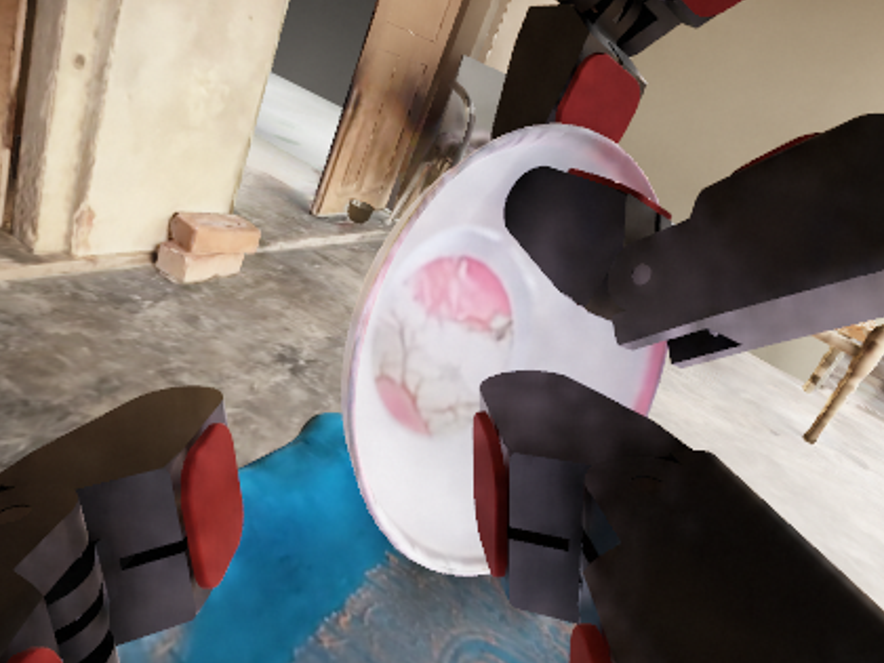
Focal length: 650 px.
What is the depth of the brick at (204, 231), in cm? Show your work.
Physical size ≈ 24.8 cm
Opposite edges: (170, 230), (260, 235)
Apparent size = √((260 − 170)² + (235 − 230)²) = 90 px
Distance = focal length × physical size ÷ apparent size = 650 × 24.8 ÷ 90 = 179.1 cm
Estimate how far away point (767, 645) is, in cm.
7.7
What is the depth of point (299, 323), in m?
1.805
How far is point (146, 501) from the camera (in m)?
0.131
